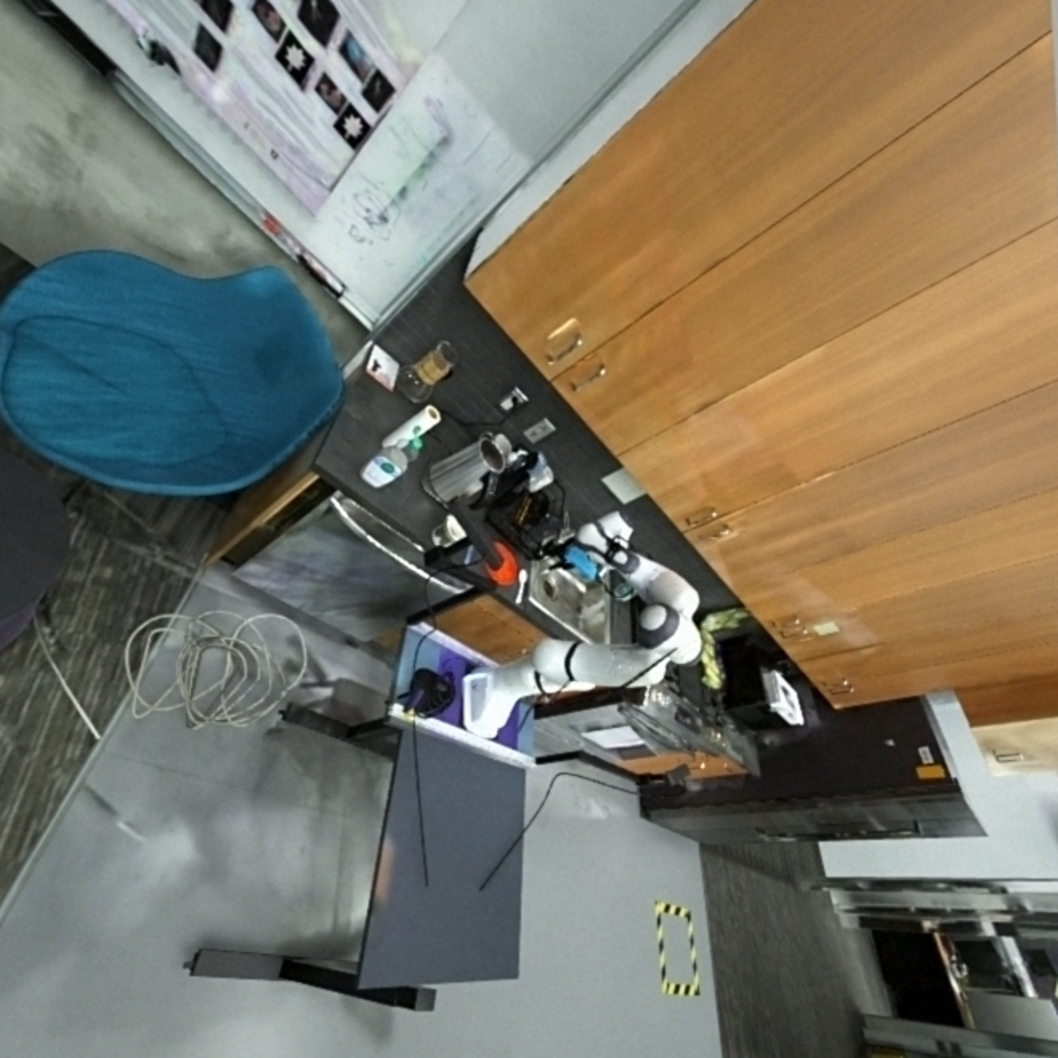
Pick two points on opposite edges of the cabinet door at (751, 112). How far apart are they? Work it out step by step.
Real span ≈ 34.8 cm
Endpoints: (705, 46), (810, 197)
Span in pixels = √((810 - 705)² + (197 - 46)²) = 184 px
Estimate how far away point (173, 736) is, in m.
1.630
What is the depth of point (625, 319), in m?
1.278
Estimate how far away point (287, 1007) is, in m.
1.610
